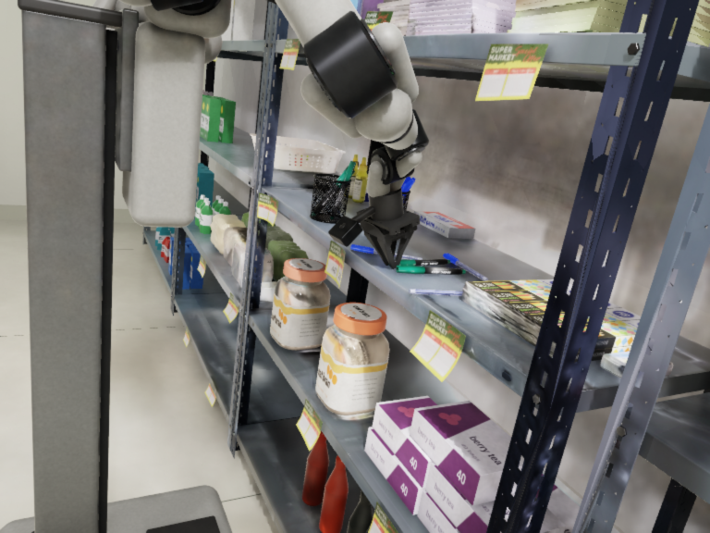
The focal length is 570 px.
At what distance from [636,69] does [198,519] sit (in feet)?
4.036

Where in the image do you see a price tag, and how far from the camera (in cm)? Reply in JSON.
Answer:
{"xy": [442, 339], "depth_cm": 82.1}

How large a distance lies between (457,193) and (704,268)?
0.689 m

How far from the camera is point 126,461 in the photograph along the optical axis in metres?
1.740

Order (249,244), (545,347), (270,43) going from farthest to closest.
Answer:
1. (249,244)
2. (270,43)
3. (545,347)

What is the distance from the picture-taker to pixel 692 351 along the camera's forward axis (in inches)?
33.22

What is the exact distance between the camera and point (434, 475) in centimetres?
92.7

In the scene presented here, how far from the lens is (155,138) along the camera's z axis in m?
0.806

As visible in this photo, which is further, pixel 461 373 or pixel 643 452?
pixel 461 373

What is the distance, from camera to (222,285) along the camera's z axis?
1.929m

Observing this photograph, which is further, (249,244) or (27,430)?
(27,430)

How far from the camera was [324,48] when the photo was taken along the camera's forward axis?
1.797ft

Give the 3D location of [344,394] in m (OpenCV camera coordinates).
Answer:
(-0.023, 0.272, 1.203)

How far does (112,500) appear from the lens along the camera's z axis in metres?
1.581

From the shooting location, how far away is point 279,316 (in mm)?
1480

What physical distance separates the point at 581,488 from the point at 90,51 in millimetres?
1182

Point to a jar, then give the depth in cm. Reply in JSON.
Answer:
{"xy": [358, 360], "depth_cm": 118.4}

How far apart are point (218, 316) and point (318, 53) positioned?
2210 mm

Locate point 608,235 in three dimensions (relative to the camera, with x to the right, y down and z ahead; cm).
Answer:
(26.5, -3.2, 59.1)
